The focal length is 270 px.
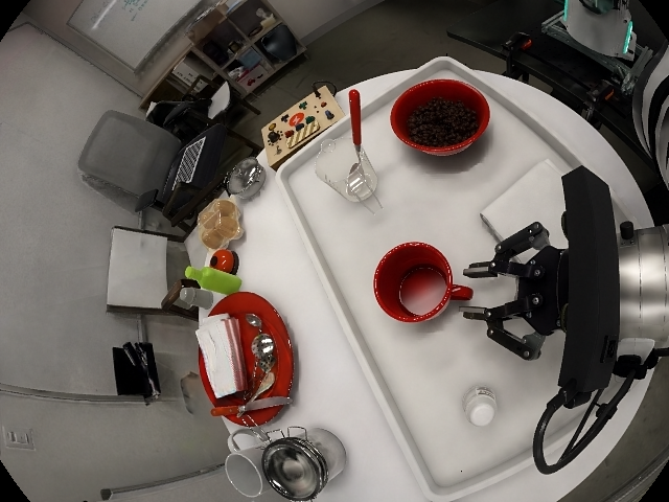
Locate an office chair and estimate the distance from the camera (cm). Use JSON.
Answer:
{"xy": [124, 166], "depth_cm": 117.0}

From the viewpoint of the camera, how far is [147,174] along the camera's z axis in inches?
51.07

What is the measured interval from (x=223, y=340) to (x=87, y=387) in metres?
0.788

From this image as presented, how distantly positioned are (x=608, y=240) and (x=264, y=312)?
0.471m

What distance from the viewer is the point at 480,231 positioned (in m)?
0.343

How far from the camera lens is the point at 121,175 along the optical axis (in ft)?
3.748

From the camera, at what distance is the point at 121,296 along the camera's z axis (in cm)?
92.6

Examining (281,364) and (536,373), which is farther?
(281,364)

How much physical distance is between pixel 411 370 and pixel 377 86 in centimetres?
56.1

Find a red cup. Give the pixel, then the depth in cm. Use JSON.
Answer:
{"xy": [423, 295], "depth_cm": 35.6}

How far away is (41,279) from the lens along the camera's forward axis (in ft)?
2.030

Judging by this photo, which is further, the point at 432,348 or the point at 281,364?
the point at 281,364

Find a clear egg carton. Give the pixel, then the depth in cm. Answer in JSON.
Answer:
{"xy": [224, 224], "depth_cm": 51.6}

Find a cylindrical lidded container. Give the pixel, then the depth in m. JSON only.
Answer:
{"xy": [316, 440], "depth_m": 0.319}

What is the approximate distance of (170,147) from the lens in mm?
1433

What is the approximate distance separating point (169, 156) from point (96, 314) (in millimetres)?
1079

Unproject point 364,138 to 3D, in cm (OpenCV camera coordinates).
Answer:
(5.7, -21.5, 48.7)

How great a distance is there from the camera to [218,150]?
130.0cm

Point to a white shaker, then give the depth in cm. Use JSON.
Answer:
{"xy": [484, 412], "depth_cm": 21.8}

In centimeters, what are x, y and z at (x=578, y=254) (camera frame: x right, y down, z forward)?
(14.0, 0.2, 11.1)

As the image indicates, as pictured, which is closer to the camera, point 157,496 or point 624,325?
point 624,325

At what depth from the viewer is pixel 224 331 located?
47.6cm
